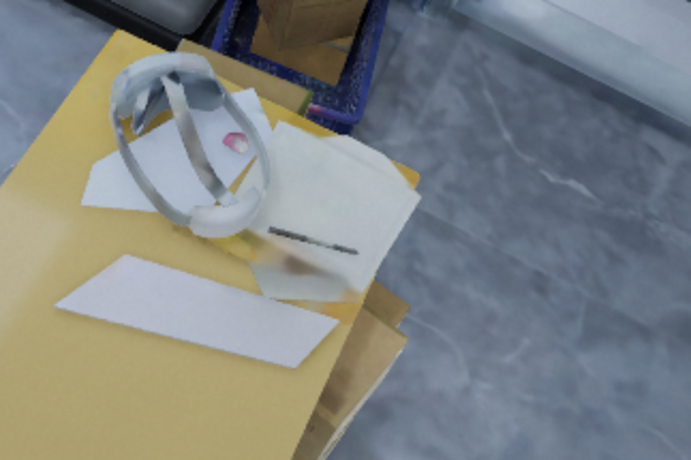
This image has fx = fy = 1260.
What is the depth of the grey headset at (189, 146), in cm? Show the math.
Actual size ≈ 31.1 cm
Edges: (133, 62), (244, 228)
Apparent size = √((244 − 133)² + (228 − 62)²) = 200 px
Distance from the camera = focal length × actual size ÷ apparent size = 1260 × 31.1 ÷ 200 = 195.9 cm
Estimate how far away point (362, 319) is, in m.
1.956
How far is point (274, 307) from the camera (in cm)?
183.7
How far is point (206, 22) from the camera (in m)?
2.901
